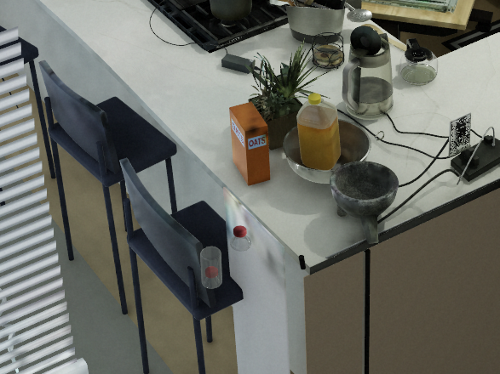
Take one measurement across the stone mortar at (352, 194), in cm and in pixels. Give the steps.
Real size: about 17.4 cm
Endpoints: (330, 186), (386, 208)
Size in the image = sqrt((386 - 330)^2 + (208 - 186)^2) = 60 px
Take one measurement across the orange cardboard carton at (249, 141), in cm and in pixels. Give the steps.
Real size: about 25.5 cm
Endpoints: (247, 102), (253, 184)
Size in the image = sqrt((253 - 247)^2 + (184 - 102)^2) = 82 px
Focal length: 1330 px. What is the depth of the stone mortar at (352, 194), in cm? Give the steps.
Distance from the camera = focal length * real size / size in the image = 1330 * 17.4 / 60 = 385.7 cm
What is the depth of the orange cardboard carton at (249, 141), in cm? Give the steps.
Distance from the camera = focal length * real size / size in the image = 1330 * 25.5 / 82 = 413.6 cm
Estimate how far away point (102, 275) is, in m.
5.218
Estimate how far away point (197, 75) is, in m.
4.661
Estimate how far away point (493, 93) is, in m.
4.432
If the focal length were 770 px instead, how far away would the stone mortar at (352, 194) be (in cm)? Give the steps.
Distance from the camera = focal length * real size / size in the image = 770 * 17.4 / 60 = 223.3 cm
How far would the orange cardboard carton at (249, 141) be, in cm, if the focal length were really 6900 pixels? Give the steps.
Distance from the camera = focal length * real size / size in the image = 6900 * 25.5 / 82 = 2145.7 cm
